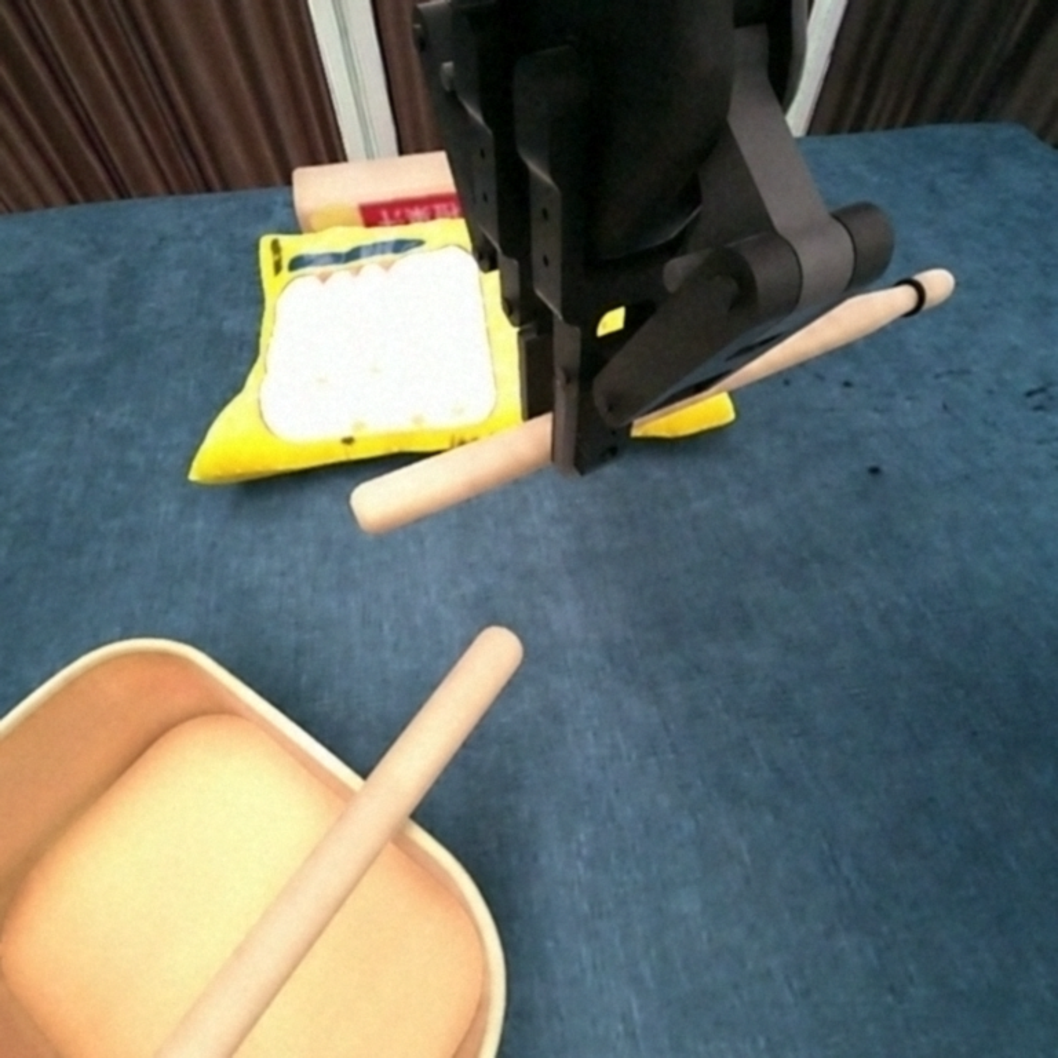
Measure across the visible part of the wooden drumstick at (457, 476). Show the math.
Actual size ≈ 1.5 cm
Opposite edges: (448, 451), (466, 498)
Size in pixels = √((466 - 448)² + (498 - 451)²) = 50 px
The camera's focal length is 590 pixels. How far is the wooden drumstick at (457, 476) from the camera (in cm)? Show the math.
Depth = focal length · actual size / size in pixels = 590 · 1.5 / 50 = 17.7 cm
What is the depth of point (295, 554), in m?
0.273
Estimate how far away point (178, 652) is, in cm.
18.8
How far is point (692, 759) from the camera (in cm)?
21.9
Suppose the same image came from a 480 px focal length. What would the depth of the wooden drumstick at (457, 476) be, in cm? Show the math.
Depth = focal length · actual size / size in pixels = 480 · 1.5 / 50 = 14.4 cm
